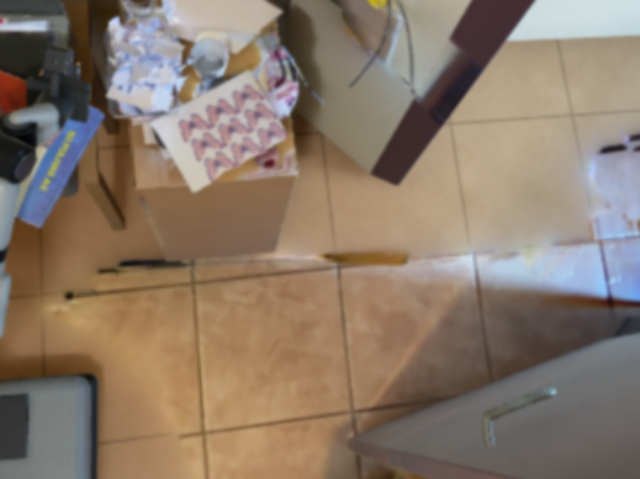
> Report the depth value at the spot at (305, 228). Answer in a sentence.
The spot at (305, 228) has a depth from the camera of 2.51 metres.
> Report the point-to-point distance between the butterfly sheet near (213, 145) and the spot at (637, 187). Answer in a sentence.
The actual distance between the butterfly sheet near (213, 145) and the spot at (637, 187) is close to 1.61 metres.
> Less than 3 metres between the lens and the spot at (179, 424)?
yes
